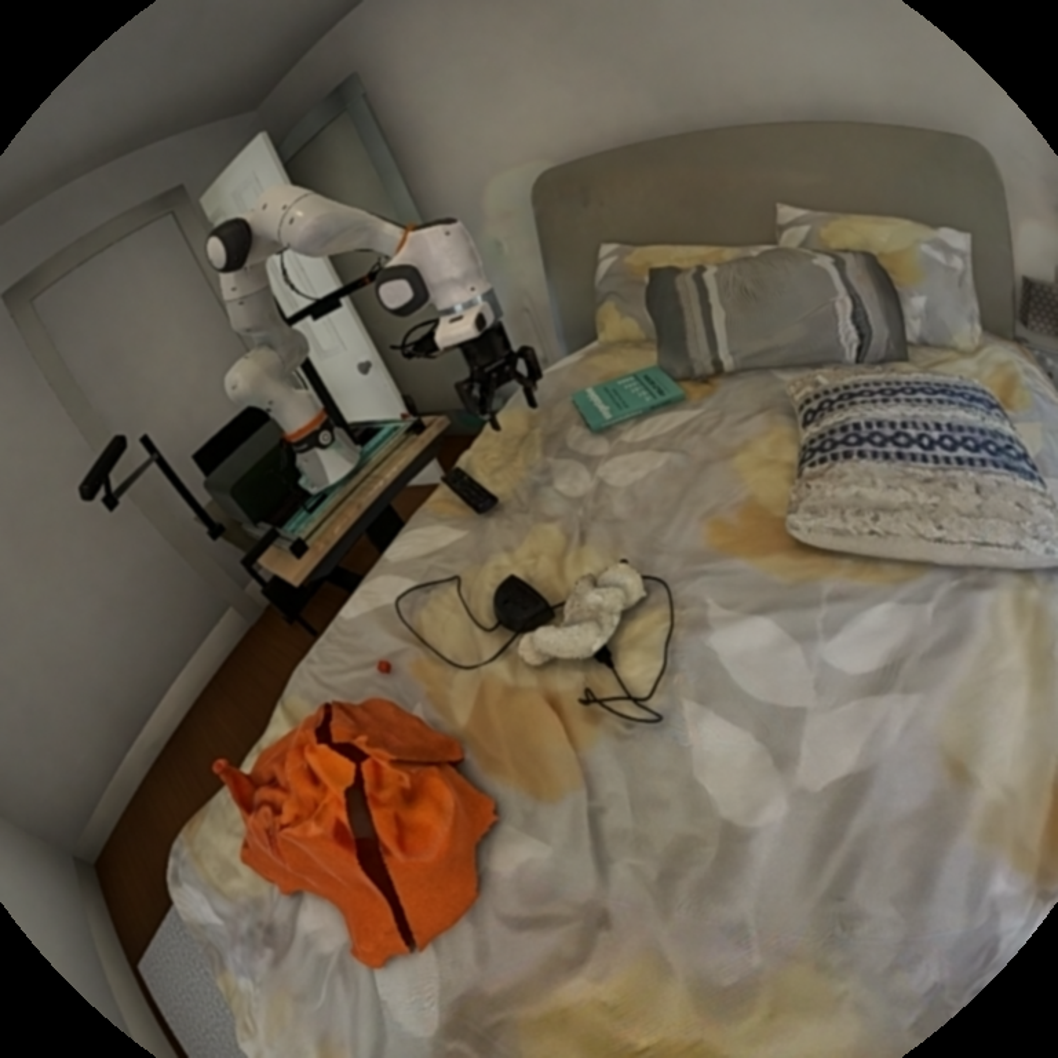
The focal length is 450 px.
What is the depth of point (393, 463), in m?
1.12
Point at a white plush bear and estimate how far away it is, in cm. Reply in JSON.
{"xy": [608, 599], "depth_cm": 56.2}
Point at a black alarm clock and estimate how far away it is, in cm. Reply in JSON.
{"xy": [510, 599], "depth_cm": 66.4}
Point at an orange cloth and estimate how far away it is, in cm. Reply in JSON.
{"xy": [276, 796], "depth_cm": 40.9}
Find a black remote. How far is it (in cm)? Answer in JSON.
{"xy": [469, 489], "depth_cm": 91.6}
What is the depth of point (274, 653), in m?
1.81
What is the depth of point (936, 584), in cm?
43.0
